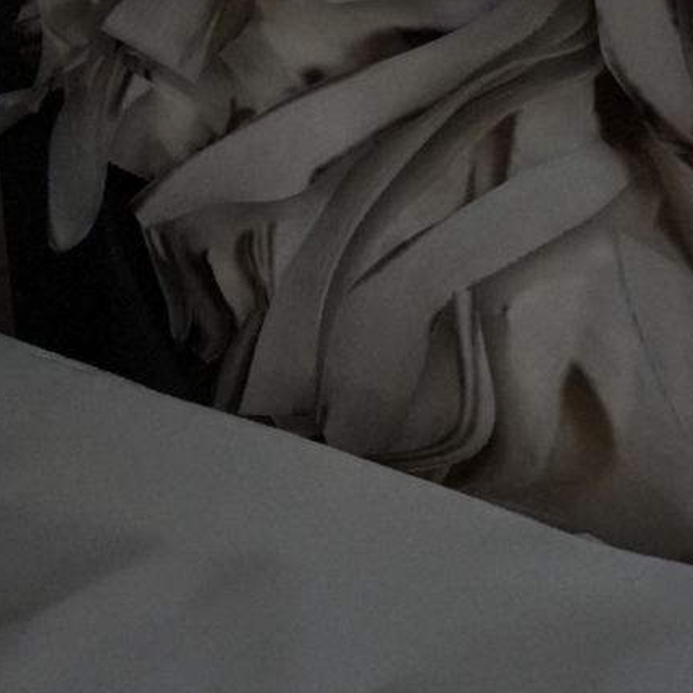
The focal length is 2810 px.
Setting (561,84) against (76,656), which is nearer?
(76,656)

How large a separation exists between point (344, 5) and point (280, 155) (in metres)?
0.06

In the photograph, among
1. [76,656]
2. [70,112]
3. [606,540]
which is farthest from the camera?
[70,112]

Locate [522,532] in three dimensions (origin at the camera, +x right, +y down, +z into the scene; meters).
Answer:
(0.054, 0.057, 0.858)

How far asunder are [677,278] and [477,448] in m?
0.09

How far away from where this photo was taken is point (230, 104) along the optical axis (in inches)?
38.57

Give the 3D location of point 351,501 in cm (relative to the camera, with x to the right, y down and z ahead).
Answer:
(0.2, 4.8, 87.1)

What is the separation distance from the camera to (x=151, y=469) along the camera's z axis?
0.89 metres

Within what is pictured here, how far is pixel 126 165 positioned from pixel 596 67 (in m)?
0.18

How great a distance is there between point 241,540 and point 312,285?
0.406 ft

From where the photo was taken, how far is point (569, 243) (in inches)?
36.60

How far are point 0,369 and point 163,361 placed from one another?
139 millimetres

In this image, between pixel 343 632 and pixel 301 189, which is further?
pixel 301 189

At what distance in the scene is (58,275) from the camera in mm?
1304

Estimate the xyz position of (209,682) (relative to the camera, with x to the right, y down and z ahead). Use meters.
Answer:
(-0.040, 0.098, 0.818)

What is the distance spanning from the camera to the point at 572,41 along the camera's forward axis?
0.95 meters

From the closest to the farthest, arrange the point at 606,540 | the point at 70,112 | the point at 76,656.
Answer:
1. the point at 76,656
2. the point at 606,540
3. the point at 70,112

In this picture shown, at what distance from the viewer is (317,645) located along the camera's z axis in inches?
32.54

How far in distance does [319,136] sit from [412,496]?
152 millimetres

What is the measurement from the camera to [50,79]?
1.00 m

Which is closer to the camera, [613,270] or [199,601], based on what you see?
[199,601]

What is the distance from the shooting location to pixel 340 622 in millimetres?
833

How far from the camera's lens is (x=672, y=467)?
0.92 metres
